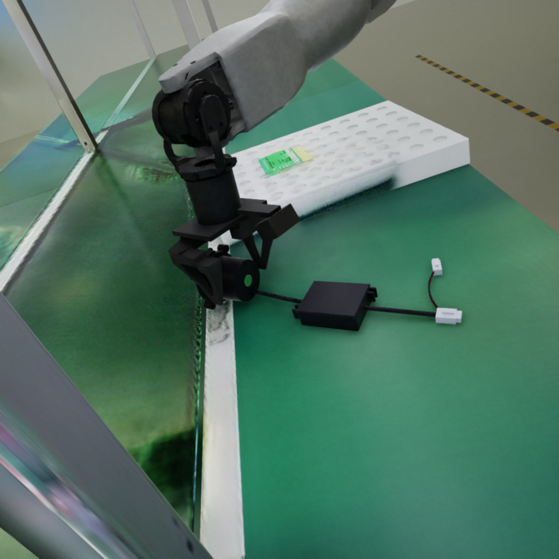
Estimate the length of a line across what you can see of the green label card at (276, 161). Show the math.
Real size ≈ 6.9 cm
Endpoints: (262, 166), (297, 154)
Apparent size = √((297 − 262)² + (166 − 154)²) = 37 px
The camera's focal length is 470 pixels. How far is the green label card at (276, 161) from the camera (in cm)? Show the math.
Depth = focal length × real size / apparent size = 470 × 6.9 / 37 = 87.6 cm
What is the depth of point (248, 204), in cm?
53.4
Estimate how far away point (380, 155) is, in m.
0.78
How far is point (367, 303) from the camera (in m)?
0.54
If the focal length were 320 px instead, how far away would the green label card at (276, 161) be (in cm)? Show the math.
Depth = focal length × real size / apparent size = 320 × 6.9 / 37 = 59.7 cm
